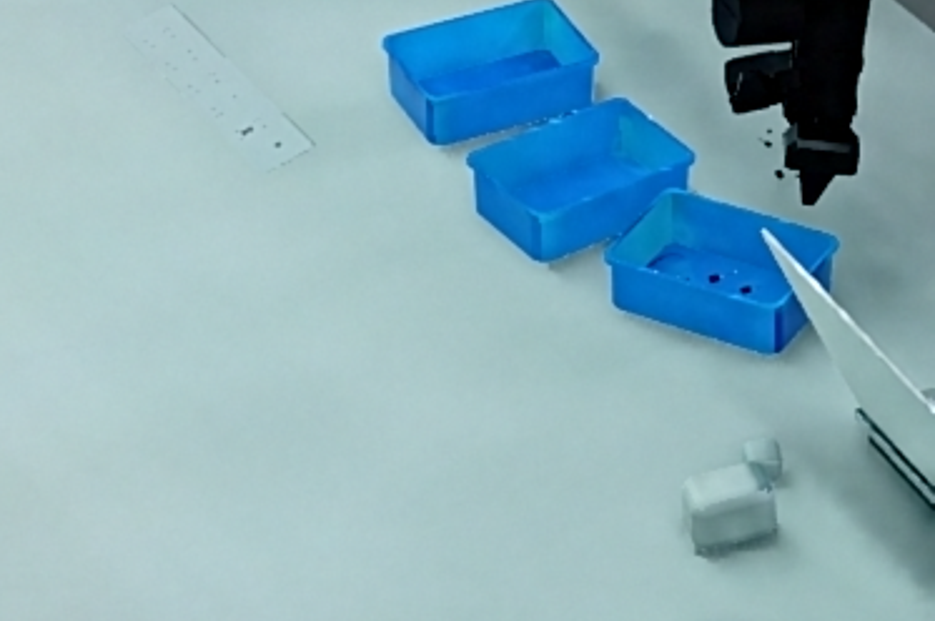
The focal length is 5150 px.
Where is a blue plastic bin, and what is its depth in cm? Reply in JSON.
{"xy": [537, 43], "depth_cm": 474.9}
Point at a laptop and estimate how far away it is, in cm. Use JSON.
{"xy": [906, 434], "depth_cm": 406.7}
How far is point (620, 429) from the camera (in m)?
4.263
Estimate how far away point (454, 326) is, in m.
4.400
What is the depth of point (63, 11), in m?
4.867
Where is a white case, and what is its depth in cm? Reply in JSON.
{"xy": [745, 487], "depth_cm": 410.0}
